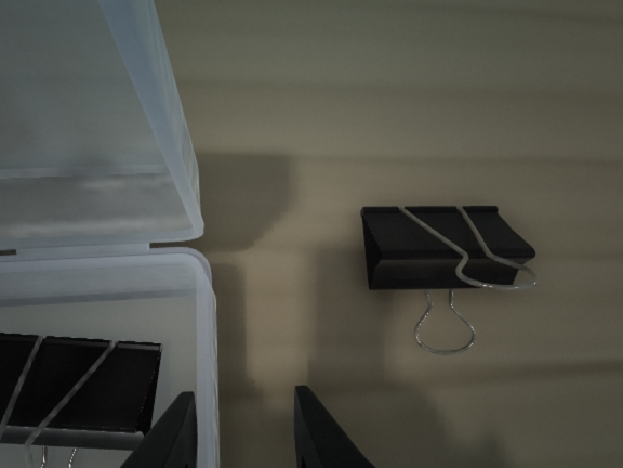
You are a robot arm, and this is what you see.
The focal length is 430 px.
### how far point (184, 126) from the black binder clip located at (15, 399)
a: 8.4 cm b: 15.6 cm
a

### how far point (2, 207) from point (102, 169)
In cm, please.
2.5 cm

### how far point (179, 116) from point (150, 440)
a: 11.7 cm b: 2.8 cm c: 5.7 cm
c

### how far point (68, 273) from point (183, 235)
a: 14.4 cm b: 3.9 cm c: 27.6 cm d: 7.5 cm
b

